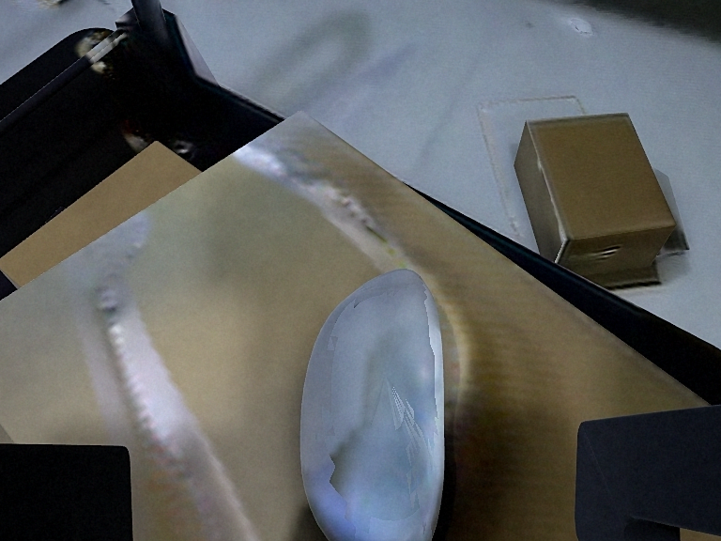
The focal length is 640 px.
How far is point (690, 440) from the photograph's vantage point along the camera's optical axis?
5.4 cm

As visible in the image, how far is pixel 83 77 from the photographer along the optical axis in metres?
0.64

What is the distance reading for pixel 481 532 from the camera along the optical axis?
0.396 ft

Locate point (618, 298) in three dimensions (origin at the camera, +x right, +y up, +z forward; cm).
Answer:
(20.0, -2.2, 50.1)

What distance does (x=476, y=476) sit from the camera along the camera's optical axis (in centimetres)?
12.6

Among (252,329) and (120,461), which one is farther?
(252,329)

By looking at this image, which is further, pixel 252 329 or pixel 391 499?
pixel 252 329

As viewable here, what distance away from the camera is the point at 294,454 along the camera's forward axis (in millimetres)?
129

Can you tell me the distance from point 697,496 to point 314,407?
77 millimetres

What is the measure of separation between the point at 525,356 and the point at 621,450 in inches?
2.90

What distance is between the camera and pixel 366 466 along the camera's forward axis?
10.6 cm

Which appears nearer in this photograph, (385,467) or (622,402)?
(385,467)

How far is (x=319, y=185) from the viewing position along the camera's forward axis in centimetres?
16.5

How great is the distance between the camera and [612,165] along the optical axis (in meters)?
0.63

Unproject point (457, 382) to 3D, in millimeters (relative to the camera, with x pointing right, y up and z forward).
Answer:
(21, -24, 137)

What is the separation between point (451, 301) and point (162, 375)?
0.07m

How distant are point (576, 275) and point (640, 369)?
1.282ft
